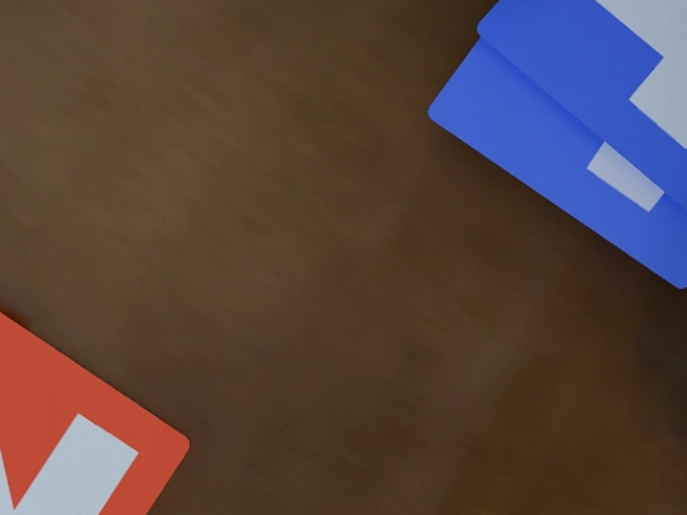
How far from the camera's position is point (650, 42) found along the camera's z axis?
0.513 meters

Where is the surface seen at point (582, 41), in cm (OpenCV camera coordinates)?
(5.9, -5.3, 51.6)

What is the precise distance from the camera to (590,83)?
0.514 meters

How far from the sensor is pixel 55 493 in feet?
1.801

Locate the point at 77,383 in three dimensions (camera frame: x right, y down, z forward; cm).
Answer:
(-7.0, 3.3, 55.3)

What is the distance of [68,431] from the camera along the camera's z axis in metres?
0.551

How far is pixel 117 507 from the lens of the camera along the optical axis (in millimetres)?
545

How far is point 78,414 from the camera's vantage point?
0.551 meters

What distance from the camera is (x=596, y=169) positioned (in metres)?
0.512

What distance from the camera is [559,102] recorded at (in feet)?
1.687

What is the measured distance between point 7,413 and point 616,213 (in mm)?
169

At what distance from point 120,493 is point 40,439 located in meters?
0.026

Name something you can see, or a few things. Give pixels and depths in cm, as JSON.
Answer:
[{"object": "blue card", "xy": [599, 187], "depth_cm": 51.1}]
